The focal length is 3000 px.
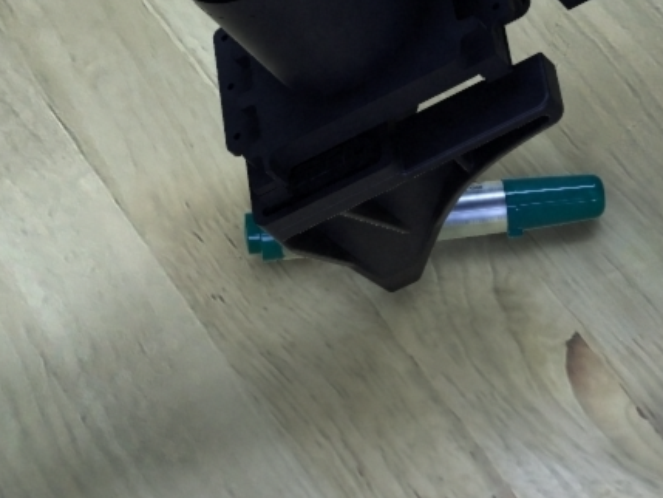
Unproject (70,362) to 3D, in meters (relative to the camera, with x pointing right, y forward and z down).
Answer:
(-0.085, 0.973, 0.037)

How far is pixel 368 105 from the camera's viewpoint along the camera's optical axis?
2.908 ft

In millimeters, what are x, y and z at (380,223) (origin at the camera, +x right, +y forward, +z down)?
(15, 935, -8)

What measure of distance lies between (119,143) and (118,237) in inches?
1.64

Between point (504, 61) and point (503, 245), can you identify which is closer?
point (504, 61)

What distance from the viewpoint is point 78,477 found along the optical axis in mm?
945

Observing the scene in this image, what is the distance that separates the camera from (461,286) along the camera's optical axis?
985 millimetres

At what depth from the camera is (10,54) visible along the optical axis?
105.8 cm

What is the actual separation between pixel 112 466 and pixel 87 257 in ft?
0.28

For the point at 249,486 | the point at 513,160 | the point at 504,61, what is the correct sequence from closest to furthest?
1. the point at 504,61
2. the point at 249,486
3. the point at 513,160

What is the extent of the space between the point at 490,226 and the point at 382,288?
0.134ft

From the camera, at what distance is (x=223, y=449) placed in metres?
0.95

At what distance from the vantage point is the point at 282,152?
35.40 inches

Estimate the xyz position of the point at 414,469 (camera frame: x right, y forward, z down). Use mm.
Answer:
(26, 941, 69)

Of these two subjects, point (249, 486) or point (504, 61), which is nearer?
point (504, 61)

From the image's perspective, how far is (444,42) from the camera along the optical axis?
880mm

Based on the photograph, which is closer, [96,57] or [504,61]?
[504,61]

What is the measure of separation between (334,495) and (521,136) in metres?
0.13

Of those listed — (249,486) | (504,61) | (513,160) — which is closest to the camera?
(504,61)

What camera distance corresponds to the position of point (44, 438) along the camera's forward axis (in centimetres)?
95.5

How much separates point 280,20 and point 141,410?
15.8 centimetres

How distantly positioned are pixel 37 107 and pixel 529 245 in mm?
181

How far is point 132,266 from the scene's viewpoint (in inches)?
39.24
